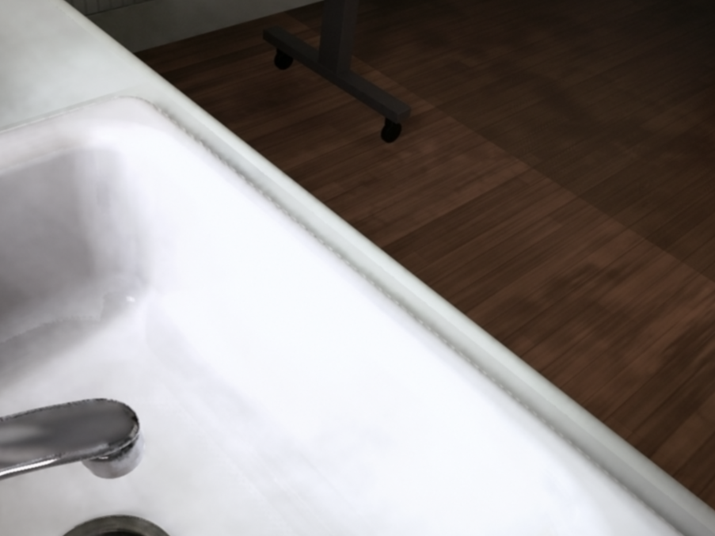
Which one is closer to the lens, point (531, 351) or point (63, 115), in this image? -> I'd say point (63, 115).
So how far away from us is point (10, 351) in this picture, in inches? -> That's 28.7 in.
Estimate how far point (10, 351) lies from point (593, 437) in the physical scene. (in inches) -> It comes to 20.4 in.
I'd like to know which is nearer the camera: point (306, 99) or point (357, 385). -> Point (357, 385) sits closer.
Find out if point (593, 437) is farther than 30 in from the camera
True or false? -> False
